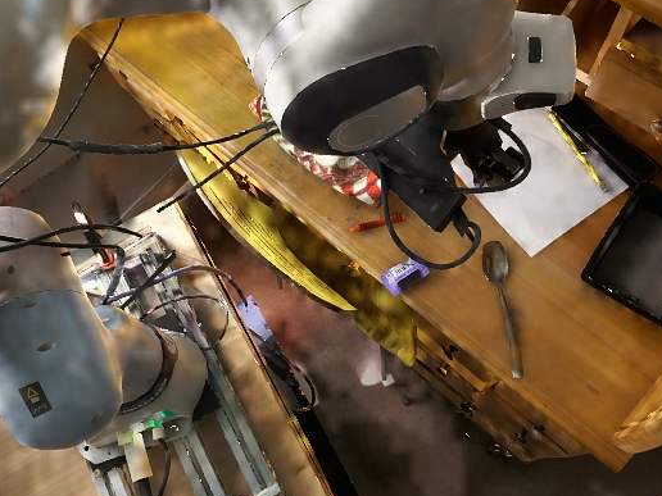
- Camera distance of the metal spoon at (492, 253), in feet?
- about 3 feet
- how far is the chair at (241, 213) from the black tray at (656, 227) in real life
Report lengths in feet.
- about 2 feet
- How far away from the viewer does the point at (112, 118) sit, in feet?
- about 5 feet
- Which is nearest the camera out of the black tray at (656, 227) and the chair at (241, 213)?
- the black tray
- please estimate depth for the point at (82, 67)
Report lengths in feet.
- about 5 feet
